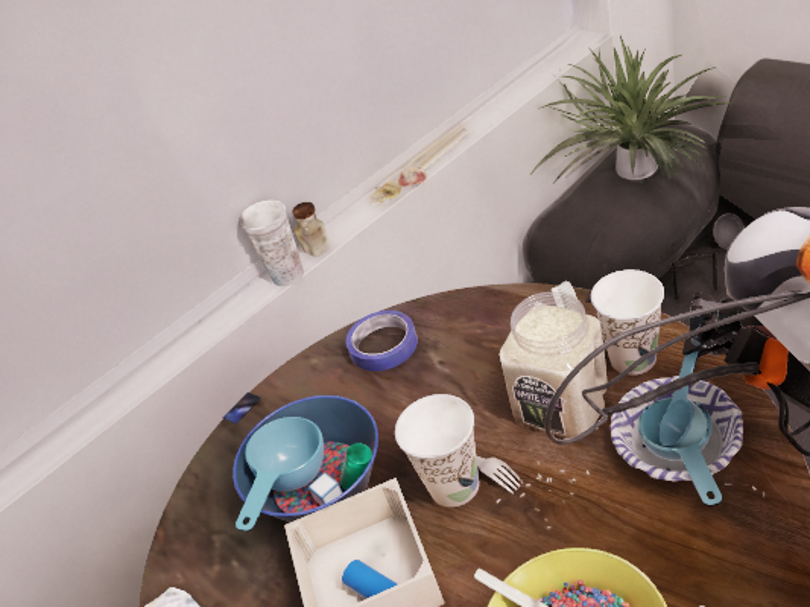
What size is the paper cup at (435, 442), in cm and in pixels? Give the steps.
True size: about 12.9 cm
Edge pixels: (432, 395), (440, 504)
Apparent size = sqrt((440 - 432)^2 + (504 - 395)^2) = 109 px
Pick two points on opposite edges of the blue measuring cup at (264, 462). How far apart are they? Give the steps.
True size: about 7.9 cm
Edge pixels: (247, 441), (288, 491)
Apparent size = sqrt((288 - 247)^2 + (491 - 441)^2) = 65 px
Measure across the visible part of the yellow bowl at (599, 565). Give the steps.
True size: about 13.1 cm
Edge pixels: (513, 571), (650, 580)
Apparent size = sqrt((650 - 513)^2 + (580 - 571)^2) = 137 px
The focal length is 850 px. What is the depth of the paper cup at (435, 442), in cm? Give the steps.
Distance = focal length * true size / apparent size = 850 * 12.9 / 109 = 100.6 cm
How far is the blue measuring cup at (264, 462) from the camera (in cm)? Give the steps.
Distance = focal length * true size / apparent size = 850 * 7.9 / 65 = 103.3 cm
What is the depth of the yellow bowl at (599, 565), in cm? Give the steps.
Distance = focal length * true size / apparent size = 850 * 13.1 / 137 = 81.3 cm
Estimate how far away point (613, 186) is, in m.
2.158
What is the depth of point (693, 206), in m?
2.202
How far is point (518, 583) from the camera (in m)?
0.840
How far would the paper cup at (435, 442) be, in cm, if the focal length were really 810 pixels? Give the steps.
Distance = focal length * true size / apparent size = 810 * 12.9 / 109 = 95.9 cm
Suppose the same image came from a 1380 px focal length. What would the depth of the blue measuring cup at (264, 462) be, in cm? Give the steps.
Distance = focal length * true size / apparent size = 1380 * 7.9 / 65 = 167.7 cm
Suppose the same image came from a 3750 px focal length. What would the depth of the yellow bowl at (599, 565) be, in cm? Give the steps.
Distance = focal length * true size / apparent size = 3750 * 13.1 / 137 = 358.6 cm
